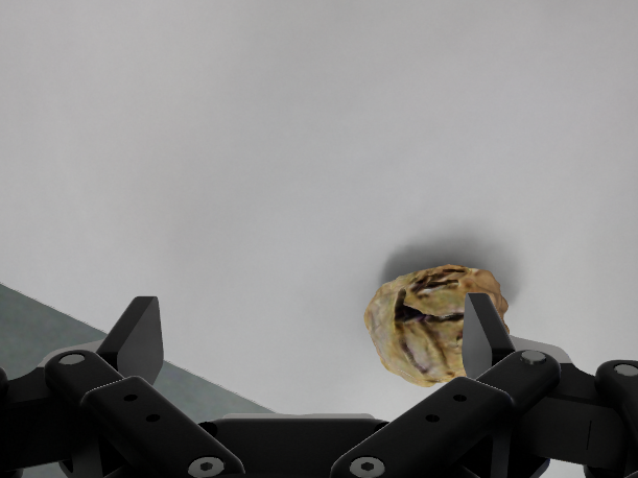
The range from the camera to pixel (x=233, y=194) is 39.5 cm.
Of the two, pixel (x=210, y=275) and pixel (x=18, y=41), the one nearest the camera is pixel (x=18, y=41).
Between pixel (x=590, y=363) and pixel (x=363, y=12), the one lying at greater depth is pixel (x=590, y=363).
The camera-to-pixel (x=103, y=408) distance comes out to 12.8 cm.
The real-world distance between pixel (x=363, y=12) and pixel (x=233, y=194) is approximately 12.5 cm.
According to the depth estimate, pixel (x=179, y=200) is 40.5 cm from the camera.
